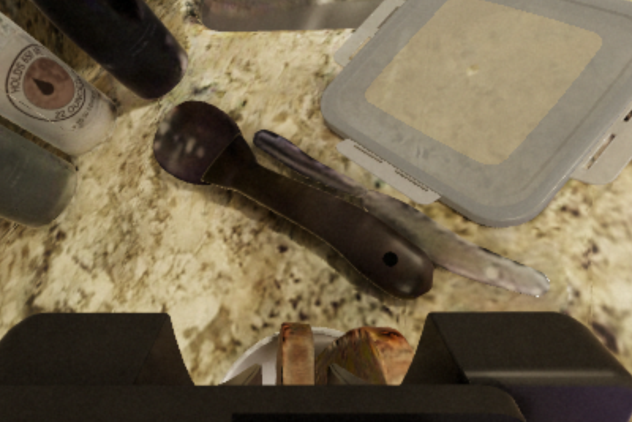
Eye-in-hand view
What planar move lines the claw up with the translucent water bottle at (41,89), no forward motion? Jog 21.8 cm left and 6.2 cm up.
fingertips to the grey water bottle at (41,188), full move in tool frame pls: It's 22.6 cm left, 2.3 cm down and 21.0 cm forward.
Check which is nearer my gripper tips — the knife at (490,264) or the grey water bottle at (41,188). The knife is nearest.
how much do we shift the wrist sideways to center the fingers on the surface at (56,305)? 19.9 cm left, approximately.
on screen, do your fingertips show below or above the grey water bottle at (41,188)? In the image, the fingertips are below the grey water bottle at (41,188).
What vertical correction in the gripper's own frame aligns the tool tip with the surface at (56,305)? The gripper's vertical error to the surface at (56,305), expressed in its own frame, is 10.4 cm down.
